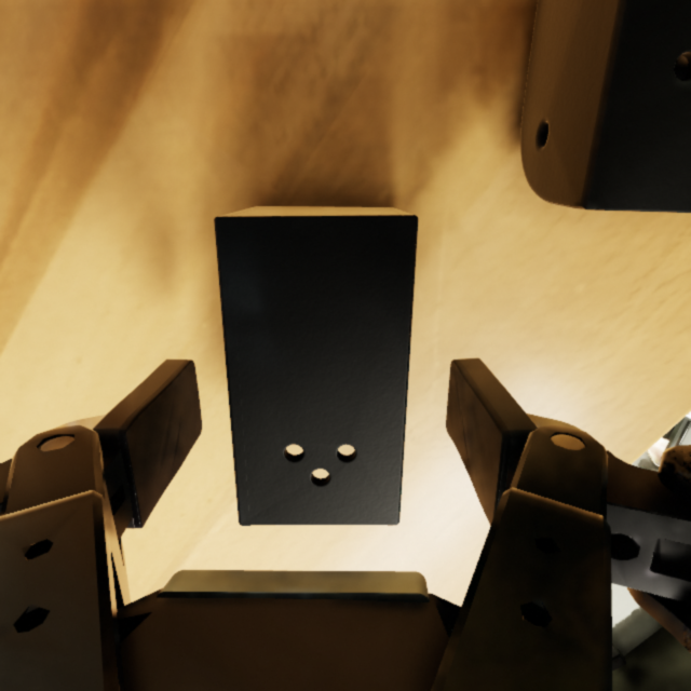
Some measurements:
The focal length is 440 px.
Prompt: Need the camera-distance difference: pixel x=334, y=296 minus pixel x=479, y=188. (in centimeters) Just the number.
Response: -3.6

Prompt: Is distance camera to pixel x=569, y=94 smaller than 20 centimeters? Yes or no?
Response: Yes.

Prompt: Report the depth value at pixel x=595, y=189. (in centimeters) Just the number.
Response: 9.3

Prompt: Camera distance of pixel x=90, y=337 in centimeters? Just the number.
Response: 14.9

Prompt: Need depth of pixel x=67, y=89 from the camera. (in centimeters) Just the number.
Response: 12.5

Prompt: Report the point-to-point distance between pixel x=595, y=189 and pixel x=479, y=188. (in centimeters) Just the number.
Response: 4.6

